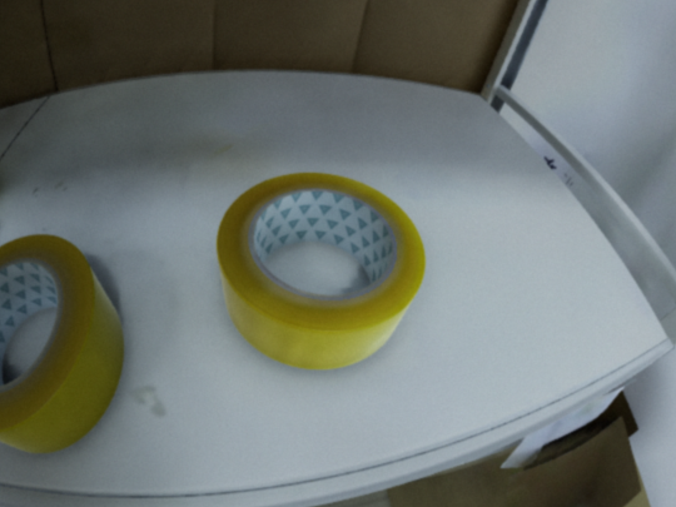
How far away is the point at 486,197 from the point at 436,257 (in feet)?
0.388

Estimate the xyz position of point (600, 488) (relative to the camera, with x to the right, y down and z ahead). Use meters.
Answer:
(0.330, 0.294, 0.283)

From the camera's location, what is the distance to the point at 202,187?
0.893 feet

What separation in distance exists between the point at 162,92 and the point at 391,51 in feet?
1.165

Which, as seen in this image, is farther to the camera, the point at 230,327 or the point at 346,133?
the point at 346,133

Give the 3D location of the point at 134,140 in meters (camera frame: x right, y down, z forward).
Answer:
(-0.206, -0.115, 0.304)

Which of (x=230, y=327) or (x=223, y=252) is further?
(x=230, y=327)

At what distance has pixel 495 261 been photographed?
0.273m

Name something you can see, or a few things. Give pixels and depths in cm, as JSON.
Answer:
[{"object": "yellow tape roll", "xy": [277, 313], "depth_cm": 15.7}]

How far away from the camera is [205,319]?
19.8 centimetres

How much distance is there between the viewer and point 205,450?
0.150 meters

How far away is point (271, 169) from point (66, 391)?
236 mm

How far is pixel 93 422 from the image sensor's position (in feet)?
0.456

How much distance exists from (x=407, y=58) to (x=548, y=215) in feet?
1.171

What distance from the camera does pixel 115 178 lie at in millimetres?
265

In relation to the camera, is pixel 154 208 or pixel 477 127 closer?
pixel 154 208

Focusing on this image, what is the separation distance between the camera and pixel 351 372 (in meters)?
0.192

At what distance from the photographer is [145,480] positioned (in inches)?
5.19
